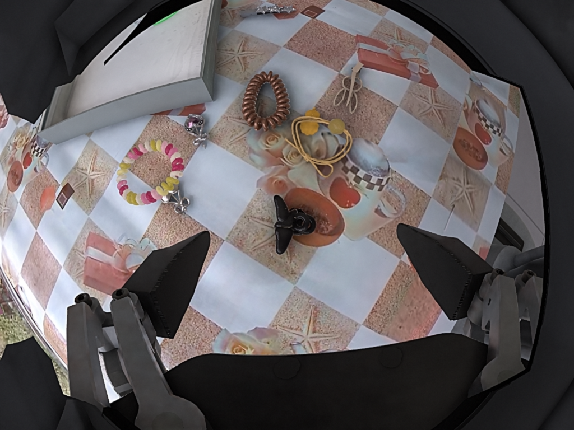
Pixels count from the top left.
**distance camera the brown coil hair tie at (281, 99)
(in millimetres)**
I'd say 205 mm.

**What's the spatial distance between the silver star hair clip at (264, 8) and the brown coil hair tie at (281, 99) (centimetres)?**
14 cm or so.

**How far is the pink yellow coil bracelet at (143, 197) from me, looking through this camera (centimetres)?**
Somewhere near 19 cm.

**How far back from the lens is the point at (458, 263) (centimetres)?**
Somewhere near 7 cm.

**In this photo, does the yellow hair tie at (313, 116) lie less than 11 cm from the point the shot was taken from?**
no

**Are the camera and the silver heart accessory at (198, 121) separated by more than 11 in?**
no

